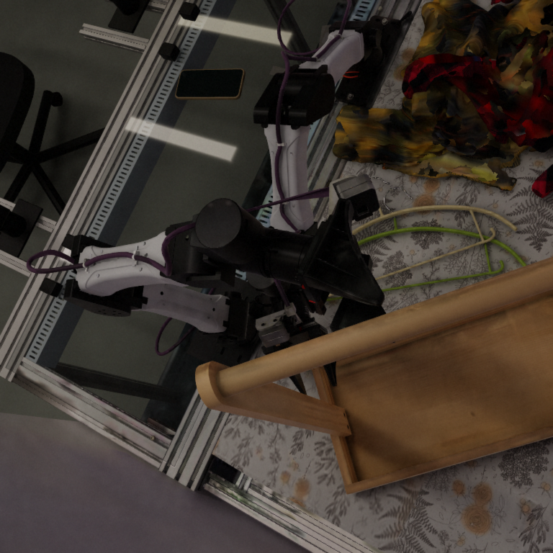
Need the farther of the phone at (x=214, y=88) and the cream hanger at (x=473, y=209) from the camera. The phone
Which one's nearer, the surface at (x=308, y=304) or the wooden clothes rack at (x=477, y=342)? The surface at (x=308, y=304)
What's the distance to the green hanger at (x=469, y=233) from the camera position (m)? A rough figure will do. Roughly 1.2m
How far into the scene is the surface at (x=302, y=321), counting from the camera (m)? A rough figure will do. Roughly 1.1m
